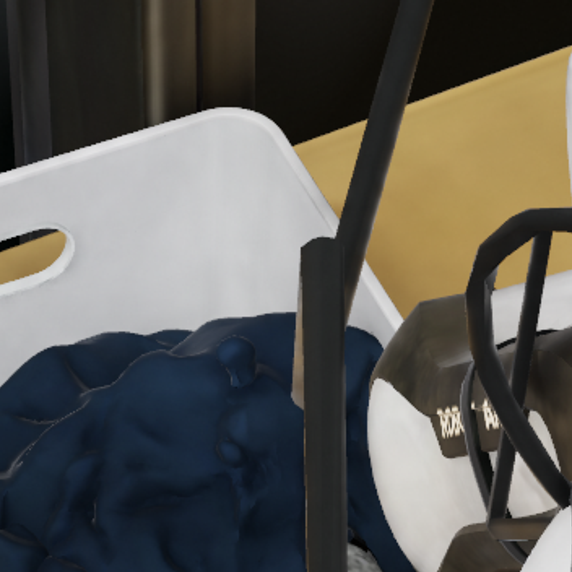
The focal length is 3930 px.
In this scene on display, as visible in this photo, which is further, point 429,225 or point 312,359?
point 429,225

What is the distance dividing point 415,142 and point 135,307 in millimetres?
220

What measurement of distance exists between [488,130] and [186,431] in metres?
0.38

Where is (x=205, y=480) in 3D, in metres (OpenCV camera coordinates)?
(-0.033, 0.080, 1.621)

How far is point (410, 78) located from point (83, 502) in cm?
66.7

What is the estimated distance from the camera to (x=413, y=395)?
113.5 cm

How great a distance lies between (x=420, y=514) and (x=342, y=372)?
402 millimetres

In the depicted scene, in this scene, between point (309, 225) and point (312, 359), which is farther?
point (309, 225)

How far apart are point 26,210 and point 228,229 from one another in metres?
0.11

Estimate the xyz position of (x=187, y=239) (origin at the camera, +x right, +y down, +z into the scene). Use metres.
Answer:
(-0.044, -0.021, 1.773)

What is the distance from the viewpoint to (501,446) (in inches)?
38.08

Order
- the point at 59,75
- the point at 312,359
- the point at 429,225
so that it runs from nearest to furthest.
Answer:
the point at 312,359 → the point at 429,225 → the point at 59,75

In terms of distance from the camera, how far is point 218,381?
1.61 m

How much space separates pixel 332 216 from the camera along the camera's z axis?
168.6 centimetres

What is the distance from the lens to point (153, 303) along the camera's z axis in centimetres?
179.2

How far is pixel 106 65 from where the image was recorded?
1.96 m

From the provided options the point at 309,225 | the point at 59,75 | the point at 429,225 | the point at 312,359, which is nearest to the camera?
the point at 312,359

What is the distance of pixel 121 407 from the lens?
1638 millimetres

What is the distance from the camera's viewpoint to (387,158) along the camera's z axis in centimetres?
96.1

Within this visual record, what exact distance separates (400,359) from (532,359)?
14.3 centimetres

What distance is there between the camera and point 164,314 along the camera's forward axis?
1.80 meters

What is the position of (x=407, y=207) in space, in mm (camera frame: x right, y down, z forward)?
(59, -38, 1915)
